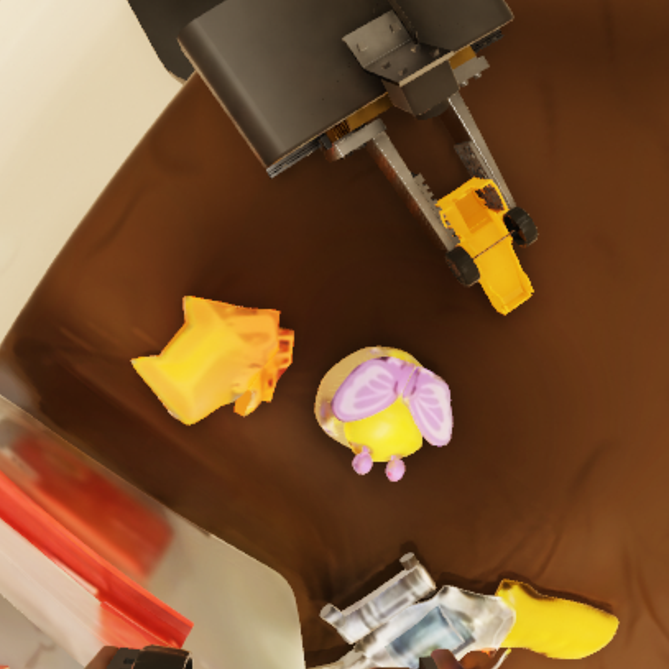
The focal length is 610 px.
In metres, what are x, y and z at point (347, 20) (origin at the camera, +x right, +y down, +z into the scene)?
(0.007, -0.138, 0.244)

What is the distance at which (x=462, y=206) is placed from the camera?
30.9 cm

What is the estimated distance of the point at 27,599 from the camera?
14.0cm

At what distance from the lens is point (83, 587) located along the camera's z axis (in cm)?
15.3

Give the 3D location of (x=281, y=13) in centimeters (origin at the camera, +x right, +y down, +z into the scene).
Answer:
(-2.1, -13.9, 23.9)

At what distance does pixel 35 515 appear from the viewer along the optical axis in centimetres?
16.5

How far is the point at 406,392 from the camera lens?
0.930ft

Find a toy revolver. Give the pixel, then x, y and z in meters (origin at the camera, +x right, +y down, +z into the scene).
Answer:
[451, 617], at (0.064, 0.152, 0.301)

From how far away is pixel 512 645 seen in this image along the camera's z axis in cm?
31.0

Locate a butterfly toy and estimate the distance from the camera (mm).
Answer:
(359, 393), 274 mm

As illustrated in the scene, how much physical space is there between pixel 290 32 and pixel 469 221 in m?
0.132

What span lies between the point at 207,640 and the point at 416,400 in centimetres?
14.3

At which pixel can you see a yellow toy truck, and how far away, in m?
[487, 249], 0.287 m

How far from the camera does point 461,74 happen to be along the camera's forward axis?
10.21 inches

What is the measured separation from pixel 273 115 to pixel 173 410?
150 millimetres

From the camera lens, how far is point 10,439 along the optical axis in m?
0.245
